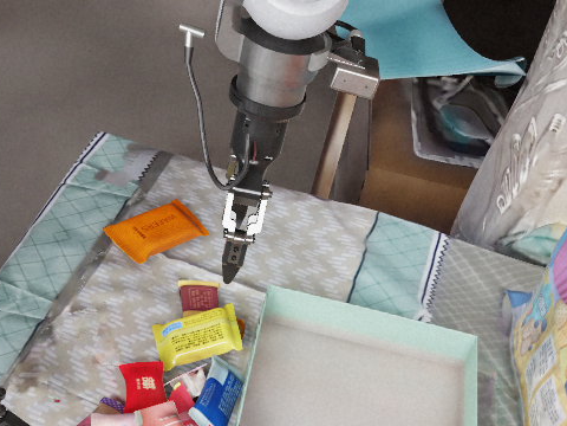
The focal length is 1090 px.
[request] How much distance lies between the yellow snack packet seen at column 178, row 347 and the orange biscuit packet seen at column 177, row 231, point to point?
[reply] ~0.6ft
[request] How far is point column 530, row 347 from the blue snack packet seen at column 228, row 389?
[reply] About 1.1ft apart.
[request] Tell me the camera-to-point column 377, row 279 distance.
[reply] Roughly 4.0ft from the viewpoint.
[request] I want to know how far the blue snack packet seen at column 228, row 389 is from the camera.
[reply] 3.4ft from the camera.
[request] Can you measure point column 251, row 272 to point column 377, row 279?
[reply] About 0.5ft, straight-line.
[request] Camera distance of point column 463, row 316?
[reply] Somewhere near 4.0ft.
